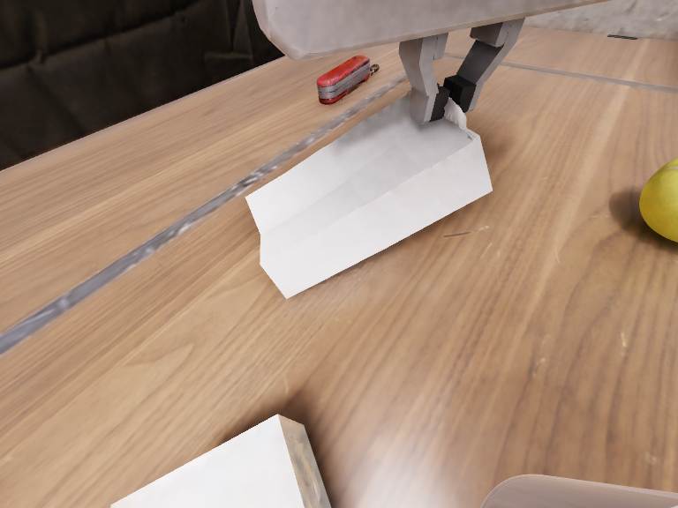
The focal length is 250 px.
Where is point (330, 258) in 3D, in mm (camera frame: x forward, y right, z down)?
(166, -5, 3)

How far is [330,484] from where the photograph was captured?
0.379ft

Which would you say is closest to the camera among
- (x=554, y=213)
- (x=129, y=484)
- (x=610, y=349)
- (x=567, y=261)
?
(x=129, y=484)

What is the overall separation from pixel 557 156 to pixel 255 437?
0.335 meters

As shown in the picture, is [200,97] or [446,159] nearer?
[446,159]

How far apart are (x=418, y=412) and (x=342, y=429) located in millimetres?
40

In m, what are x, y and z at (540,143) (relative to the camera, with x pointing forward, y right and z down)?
(0.267, 0.211, -0.116)

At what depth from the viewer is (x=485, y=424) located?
12.5cm

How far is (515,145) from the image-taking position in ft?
0.879

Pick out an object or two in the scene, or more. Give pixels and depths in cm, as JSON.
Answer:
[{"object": "red pocket knife", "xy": [360, 66], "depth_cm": 36.5}, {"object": "white folded sheet", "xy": [411, 161], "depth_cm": 15.6}]

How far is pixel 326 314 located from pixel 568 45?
62.8 cm

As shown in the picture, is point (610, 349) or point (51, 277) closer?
point (610, 349)

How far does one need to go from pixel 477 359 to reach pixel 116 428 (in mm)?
197

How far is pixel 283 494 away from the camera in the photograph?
7.5 centimetres

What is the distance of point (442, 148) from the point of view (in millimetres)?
151

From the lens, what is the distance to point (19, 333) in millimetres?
170

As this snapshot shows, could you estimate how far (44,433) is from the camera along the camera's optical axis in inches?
5.29

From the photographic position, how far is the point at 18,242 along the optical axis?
223mm
